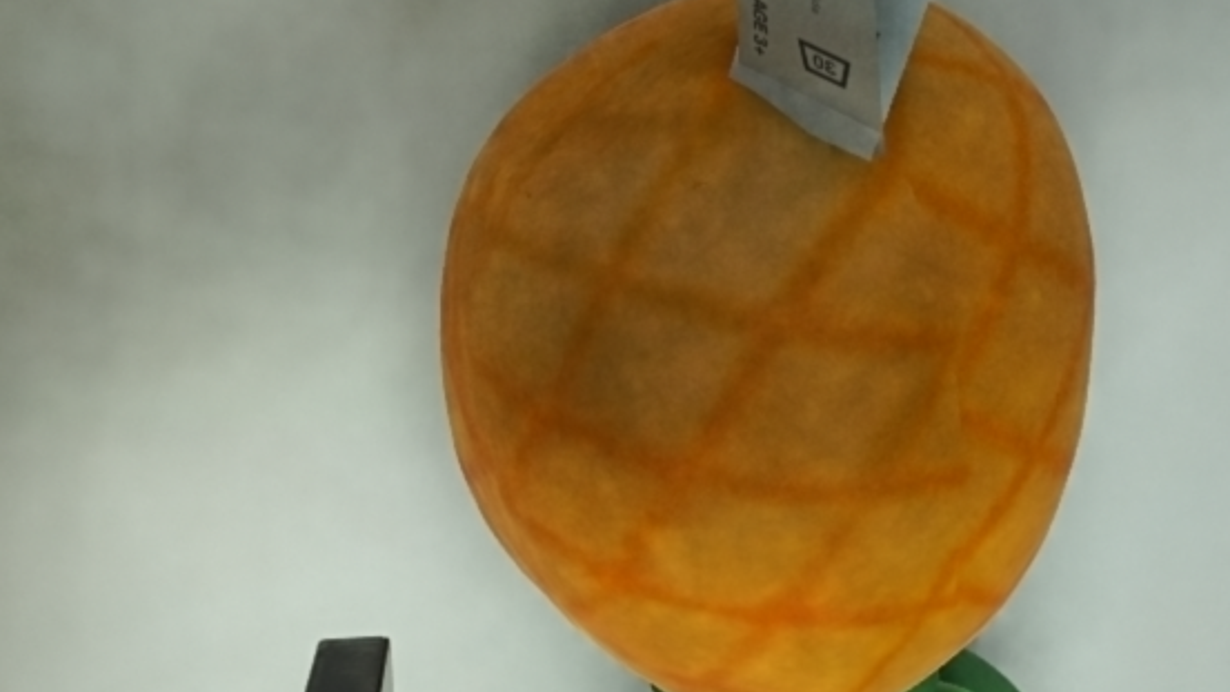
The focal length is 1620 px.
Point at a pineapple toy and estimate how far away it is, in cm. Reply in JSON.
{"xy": [741, 205], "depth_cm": 18.1}
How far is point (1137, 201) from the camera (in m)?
0.257
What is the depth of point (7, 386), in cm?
27.3
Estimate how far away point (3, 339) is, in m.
0.270
